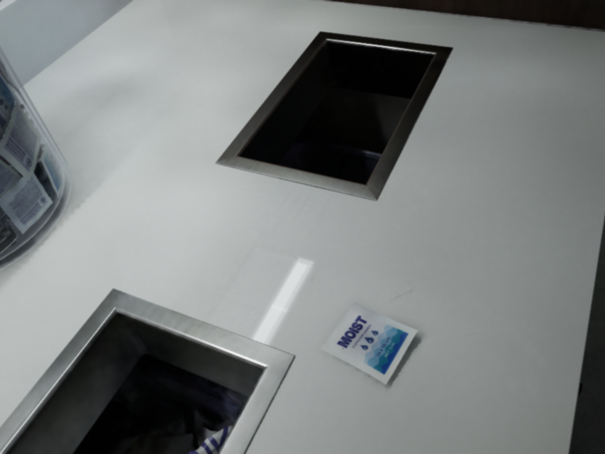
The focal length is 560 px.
1. Give me the depth of the blue white wipe packet at <362, 329>. Tell me briefly.
Maybe 44.6 centimetres.
2. Given 130 centimetres, is the surface at <313, 231> nearer the camera than that? True or false?
true
3. in the picture how much farther away the surface at <118, 133> is than the surface at <571, 277>
Tell me briefly.
I'd say 21.6 centimetres.
4. Of the surface at <85, 438> and the surface at <292, 389>, which one is farther from the camera? Tell me briefly.
The surface at <85, 438>.
5. How far is it from the blue white wipe packet at <362, 329> over to the surface at <292, 389>? Tell me briefly.
The distance is about 7.3 centimetres.
6. In this picture, how far from the camera is the surface at <580, 252>? Tell me briefly.
47.4 centimetres, roughly.
7. Is the gap between the camera and the surface at <537, 298> smaller than 90 centimetres? True or false?
true
